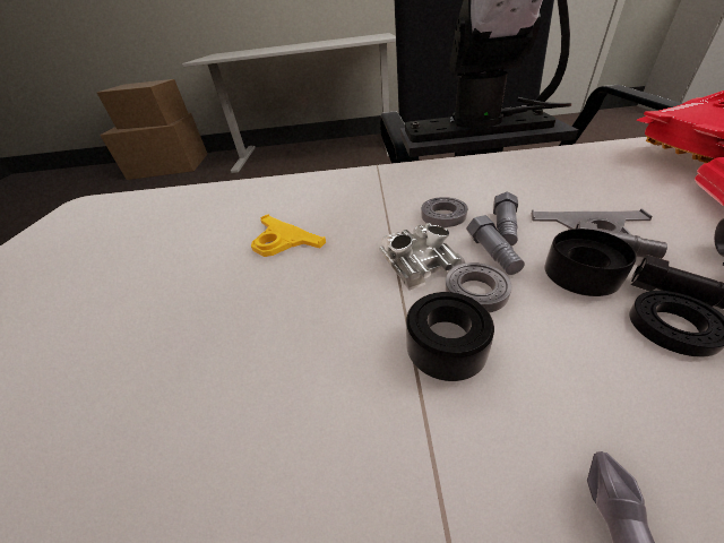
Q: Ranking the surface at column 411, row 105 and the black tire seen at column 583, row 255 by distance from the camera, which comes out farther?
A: The surface at column 411, row 105.
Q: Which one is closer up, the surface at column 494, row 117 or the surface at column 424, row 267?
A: The surface at column 424, row 267.
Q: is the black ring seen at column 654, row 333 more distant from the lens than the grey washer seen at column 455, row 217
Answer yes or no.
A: No.
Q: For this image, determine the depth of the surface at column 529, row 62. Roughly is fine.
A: Around 88 cm.
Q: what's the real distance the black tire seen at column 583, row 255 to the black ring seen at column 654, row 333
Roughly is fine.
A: Around 7 cm.
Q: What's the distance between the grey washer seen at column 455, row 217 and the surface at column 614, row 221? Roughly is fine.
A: Around 13 cm.
